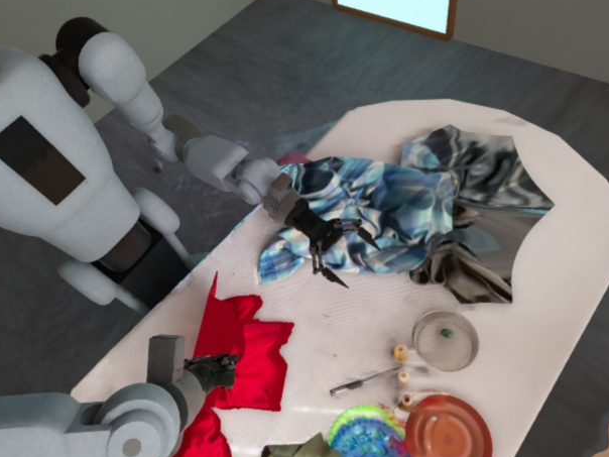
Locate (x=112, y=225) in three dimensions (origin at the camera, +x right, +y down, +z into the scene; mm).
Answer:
(-398, -6, 849)

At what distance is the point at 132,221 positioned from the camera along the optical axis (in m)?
0.89

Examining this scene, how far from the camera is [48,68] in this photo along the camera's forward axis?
68.1cm

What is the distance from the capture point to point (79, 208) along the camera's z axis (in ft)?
2.48

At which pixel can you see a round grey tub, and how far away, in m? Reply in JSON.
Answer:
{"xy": [452, 360], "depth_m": 0.815}

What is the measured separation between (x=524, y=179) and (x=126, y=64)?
34.52 inches

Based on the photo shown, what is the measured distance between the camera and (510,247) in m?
0.88

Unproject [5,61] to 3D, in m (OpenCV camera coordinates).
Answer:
(-0.470, -0.263, 0.642)

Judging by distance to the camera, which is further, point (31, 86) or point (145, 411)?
point (31, 86)

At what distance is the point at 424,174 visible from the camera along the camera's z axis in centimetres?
97.8

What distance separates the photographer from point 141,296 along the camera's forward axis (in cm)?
105.7

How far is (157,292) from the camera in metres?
1.11

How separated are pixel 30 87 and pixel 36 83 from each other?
0.50 inches

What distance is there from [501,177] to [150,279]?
89.1cm

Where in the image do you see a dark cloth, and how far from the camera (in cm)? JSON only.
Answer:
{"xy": [479, 265], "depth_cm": 87.0}

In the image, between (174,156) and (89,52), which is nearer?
(89,52)

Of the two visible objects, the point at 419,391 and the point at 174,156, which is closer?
the point at 419,391

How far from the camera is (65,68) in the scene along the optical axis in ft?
2.27

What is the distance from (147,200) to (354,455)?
69.9 centimetres
